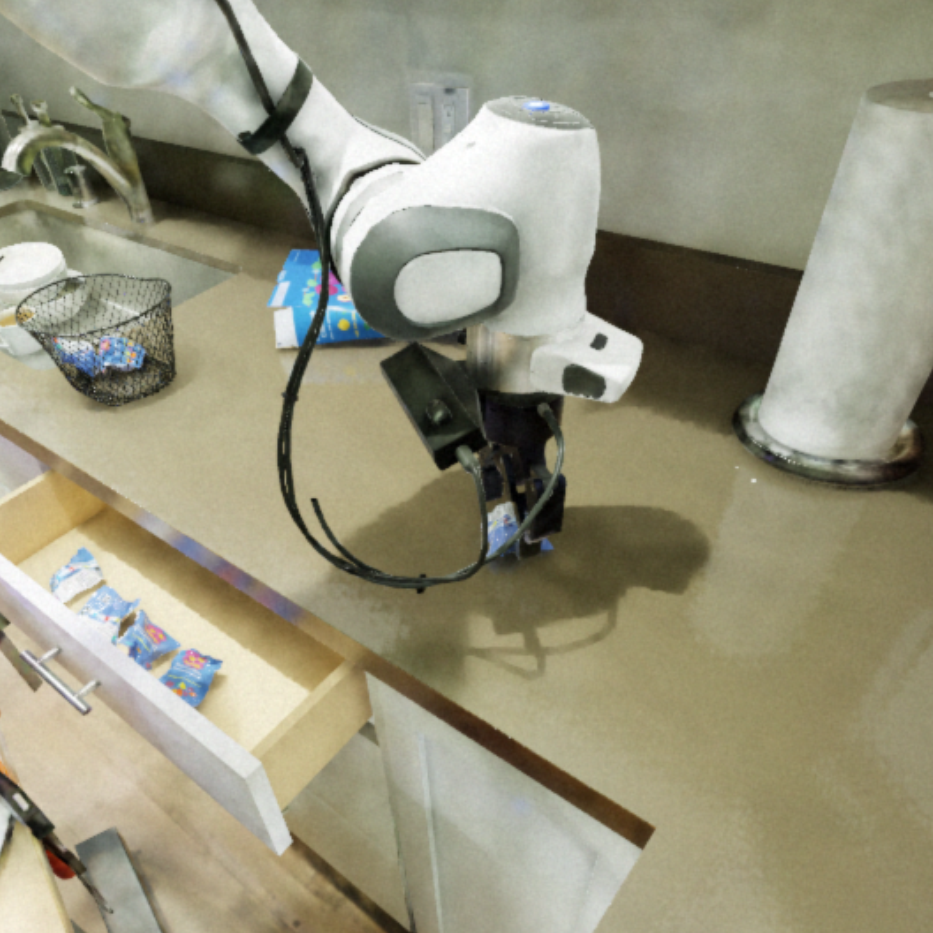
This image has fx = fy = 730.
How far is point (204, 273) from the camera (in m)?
1.306
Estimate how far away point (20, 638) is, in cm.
194.3
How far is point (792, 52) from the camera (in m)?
0.705
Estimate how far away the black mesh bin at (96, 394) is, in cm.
95.5
